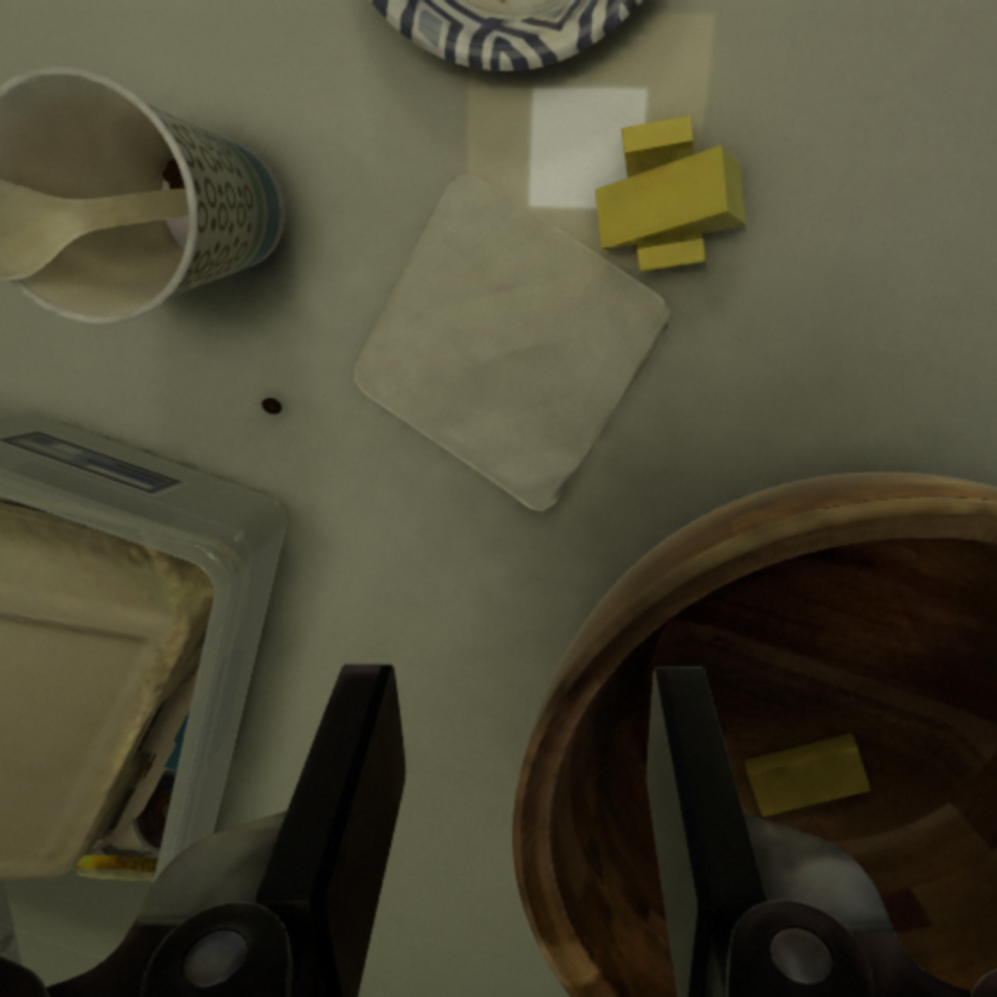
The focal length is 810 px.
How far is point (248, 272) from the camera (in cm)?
41.5
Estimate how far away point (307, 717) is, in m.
0.499
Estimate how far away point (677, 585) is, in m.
0.286
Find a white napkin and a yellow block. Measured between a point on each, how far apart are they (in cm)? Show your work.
White napkin: pixel (516, 376), depth ≈ 41.7 cm
Yellow block: pixel (703, 206), depth ≈ 34.6 cm
Difference in the image plane ≈ 10.3 cm
Depth difference = 41.7 - 34.6 = 7.1 cm
Straight-line distance = √(difference in the image plane² + depth difference²) = √(10.3² + 7.1²) = 12.5 cm
